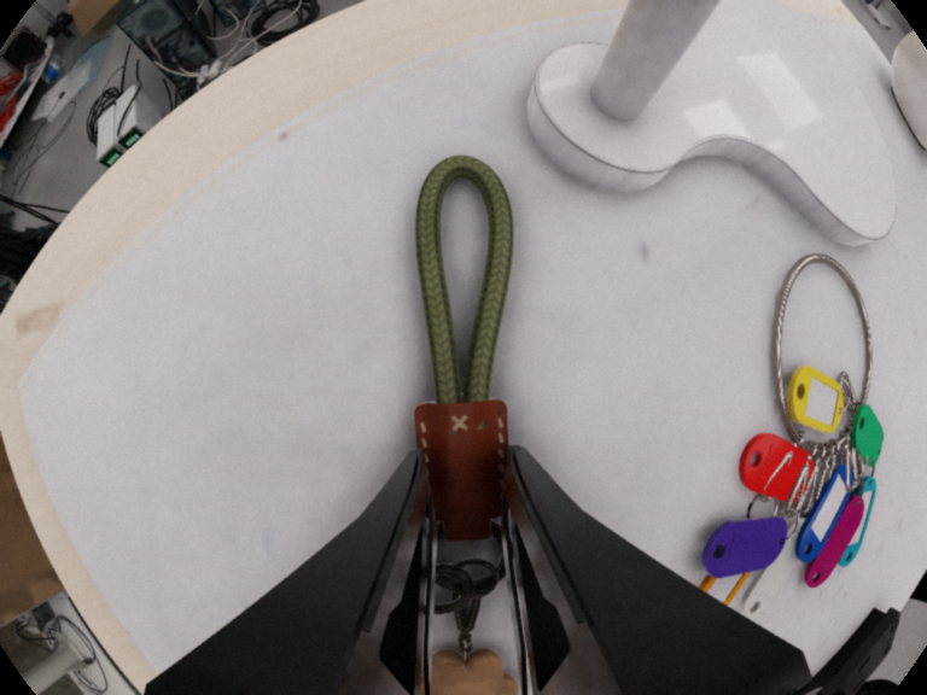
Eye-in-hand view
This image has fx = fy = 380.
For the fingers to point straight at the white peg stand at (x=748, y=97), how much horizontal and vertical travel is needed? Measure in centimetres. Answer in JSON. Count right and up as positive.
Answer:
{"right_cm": 11.3, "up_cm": 11.4}
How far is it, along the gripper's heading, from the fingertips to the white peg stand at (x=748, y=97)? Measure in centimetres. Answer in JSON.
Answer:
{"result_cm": 5.6}
